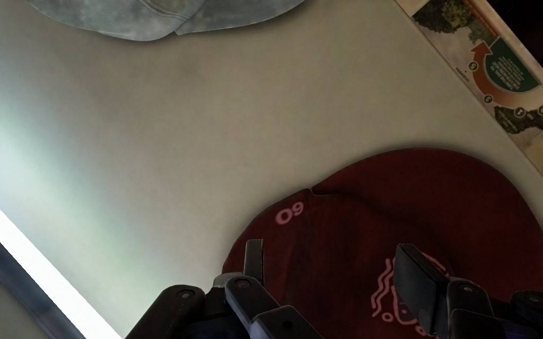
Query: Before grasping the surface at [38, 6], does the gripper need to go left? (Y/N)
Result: Y.
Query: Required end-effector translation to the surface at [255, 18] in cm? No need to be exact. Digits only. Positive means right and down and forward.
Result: [-4, -14, 13]
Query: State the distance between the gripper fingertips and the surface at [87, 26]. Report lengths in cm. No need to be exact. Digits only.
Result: 24
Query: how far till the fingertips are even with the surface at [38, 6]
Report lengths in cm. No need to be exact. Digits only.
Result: 11
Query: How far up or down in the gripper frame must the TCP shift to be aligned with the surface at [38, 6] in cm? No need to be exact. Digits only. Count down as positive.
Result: -14
